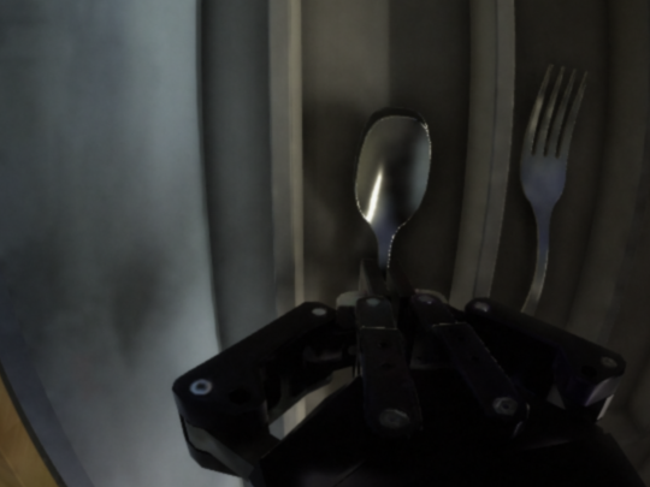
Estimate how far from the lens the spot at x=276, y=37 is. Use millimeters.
119 mm
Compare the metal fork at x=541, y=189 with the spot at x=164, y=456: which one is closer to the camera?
the spot at x=164, y=456
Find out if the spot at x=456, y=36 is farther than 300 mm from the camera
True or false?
false
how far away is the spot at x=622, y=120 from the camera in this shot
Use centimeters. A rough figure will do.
14 cm
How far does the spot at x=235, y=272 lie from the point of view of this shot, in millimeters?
190 mm
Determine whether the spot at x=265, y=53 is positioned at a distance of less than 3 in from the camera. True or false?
false
